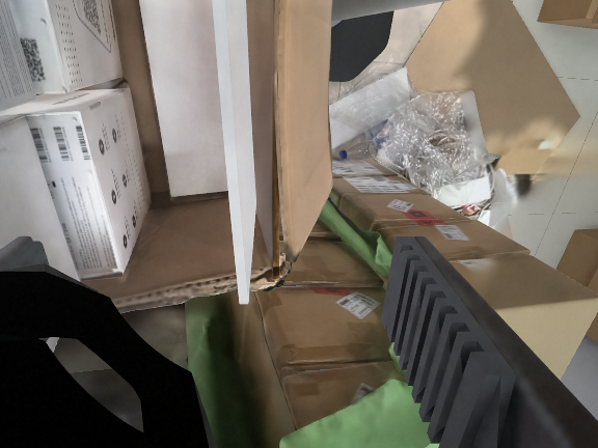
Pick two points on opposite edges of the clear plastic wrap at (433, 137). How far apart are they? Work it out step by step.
True size ≈ 31.3 cm
Edge pixels: (406, 102), (461, 171)
Apparent size = √((461 − 406)² + (171 − 102)²) = 88 px
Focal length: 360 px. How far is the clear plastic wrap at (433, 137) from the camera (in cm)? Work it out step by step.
Depth = focal length × true size ÷ apparent size = 360 × 31.3 ÷ 88 = 128.0 cm
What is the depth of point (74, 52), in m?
0.23
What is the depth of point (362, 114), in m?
1.31
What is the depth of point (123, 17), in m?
0.34
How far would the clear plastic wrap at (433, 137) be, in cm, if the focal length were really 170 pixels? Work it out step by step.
Depth = focal length × true size ÷ apparent size = 170 × 31.3 ÷ 88 = 60.5 cm
